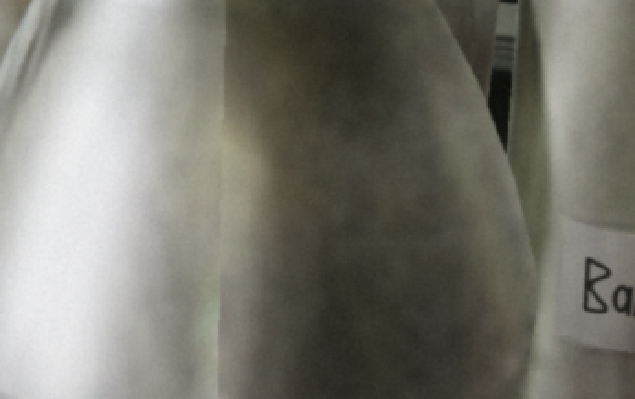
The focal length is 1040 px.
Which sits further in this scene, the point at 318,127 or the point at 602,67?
the point at 602,67

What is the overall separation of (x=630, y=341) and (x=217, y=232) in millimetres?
191

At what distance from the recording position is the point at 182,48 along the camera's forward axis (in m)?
0.082

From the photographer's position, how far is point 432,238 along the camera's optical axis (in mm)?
87

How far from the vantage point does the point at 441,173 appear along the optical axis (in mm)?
88

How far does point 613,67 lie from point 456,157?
142mm

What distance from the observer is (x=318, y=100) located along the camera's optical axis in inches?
3.26

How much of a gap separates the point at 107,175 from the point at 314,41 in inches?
0.77

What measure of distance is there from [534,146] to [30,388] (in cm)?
17.7

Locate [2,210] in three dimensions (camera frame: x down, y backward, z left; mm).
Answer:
(1, -88, 26)

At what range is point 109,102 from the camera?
83 mm

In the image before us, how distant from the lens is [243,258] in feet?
0.266

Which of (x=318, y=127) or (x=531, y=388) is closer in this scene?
(x=318, y=127)

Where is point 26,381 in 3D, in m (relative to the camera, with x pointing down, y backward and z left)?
(0.015, -0.086, 0.024)

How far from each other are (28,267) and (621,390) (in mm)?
203

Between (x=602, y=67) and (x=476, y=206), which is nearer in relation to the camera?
(x=476, y=206)

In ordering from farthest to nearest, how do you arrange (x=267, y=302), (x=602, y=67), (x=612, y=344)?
(x=612, y=344)
(x=602, y=67)
(x=267, y=302)

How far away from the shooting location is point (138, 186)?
81 mm

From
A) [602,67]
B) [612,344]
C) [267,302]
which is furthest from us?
[612,344]

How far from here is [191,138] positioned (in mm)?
81

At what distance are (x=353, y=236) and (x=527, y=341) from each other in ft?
0.087

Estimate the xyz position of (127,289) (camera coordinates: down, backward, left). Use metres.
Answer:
(0.007, -0.082, 0.015)

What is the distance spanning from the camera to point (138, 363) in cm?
8.2
